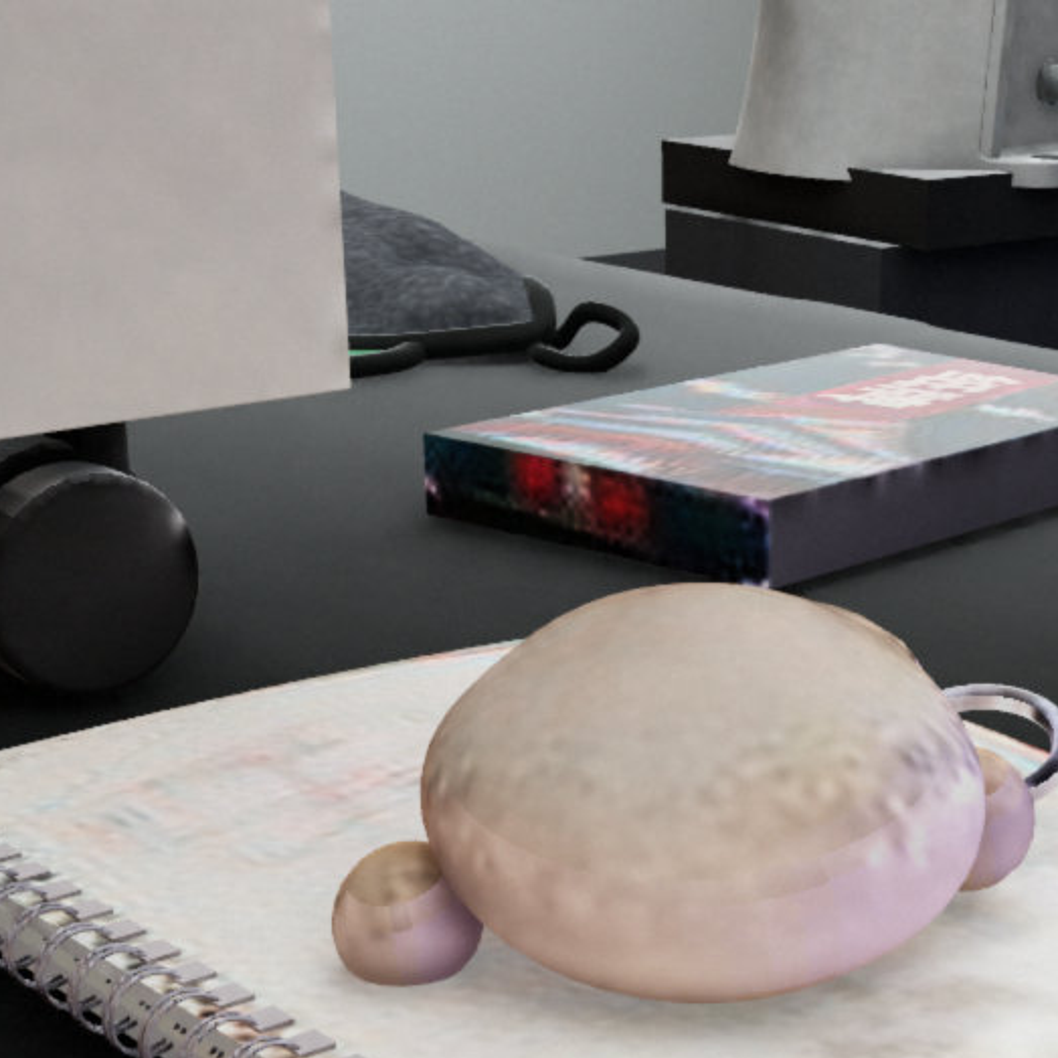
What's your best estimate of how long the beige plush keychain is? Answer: 7.8cm
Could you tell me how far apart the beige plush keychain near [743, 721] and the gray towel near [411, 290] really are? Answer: 47.1cm
